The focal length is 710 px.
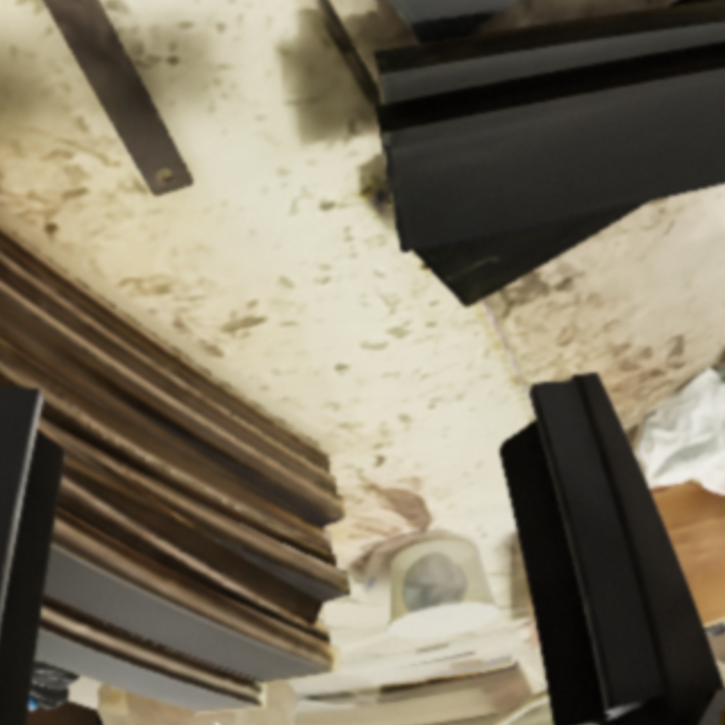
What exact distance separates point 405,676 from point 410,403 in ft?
2.252

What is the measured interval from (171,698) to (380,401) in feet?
0.722

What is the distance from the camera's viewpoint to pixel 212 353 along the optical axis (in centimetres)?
38.4

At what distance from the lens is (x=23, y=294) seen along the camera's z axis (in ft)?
0.967

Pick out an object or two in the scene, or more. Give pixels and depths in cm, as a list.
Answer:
- black board [630,151]: 21.1 cm

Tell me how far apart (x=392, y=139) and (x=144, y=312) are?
0.201m

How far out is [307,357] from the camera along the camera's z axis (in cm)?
39.5

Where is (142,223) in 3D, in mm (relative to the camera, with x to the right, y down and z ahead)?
(-99, -61, 306)

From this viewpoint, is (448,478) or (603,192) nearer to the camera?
(603,192)

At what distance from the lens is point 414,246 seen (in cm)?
23.1

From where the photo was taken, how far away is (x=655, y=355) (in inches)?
16.26

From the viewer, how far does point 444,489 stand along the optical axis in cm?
53.8

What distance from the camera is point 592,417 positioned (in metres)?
0.112

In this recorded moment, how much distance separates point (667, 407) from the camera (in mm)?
452

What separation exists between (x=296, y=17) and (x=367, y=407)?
0.256 metres

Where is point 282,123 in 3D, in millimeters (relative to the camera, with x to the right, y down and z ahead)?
(-31, -96, 273)
